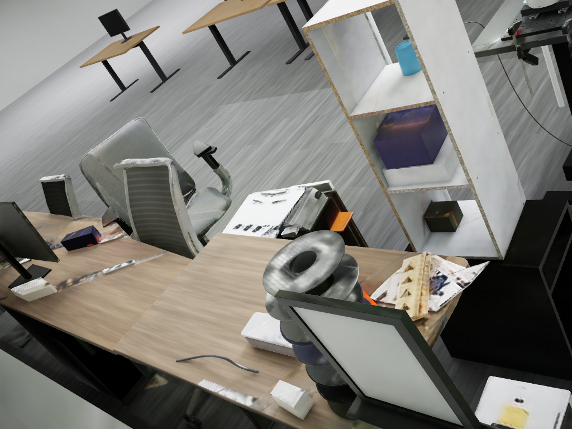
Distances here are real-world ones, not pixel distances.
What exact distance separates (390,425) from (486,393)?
78.0 cm

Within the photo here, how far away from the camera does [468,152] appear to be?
1726 mm

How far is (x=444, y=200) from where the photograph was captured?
7.358 ft

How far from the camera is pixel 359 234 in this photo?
3006 millimetres

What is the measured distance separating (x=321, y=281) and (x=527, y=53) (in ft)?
4.69

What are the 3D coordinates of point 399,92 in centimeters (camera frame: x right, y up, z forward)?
(33.8, 36.5, 175.7)

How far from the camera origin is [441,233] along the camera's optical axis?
2123 mm

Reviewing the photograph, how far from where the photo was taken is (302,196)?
2.83 m

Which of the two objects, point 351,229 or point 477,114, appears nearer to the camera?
point 477,114

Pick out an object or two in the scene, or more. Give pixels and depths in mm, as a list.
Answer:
- spool [315,357]: 1324 mm
- small white carton [296,397]: 1478 mm
- wooden plank [416,272]: 1647 mm

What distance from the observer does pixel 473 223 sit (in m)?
2.08

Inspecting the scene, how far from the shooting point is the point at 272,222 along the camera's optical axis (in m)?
2.75

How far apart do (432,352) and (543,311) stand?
1.21m

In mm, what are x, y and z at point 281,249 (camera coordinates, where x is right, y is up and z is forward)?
(-11, -80, 1333)

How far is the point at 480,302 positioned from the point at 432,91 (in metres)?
0.85

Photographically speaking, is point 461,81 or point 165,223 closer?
point 461,81

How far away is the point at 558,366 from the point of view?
81.65 inches

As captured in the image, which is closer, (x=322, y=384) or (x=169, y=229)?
(x=322, y=384)
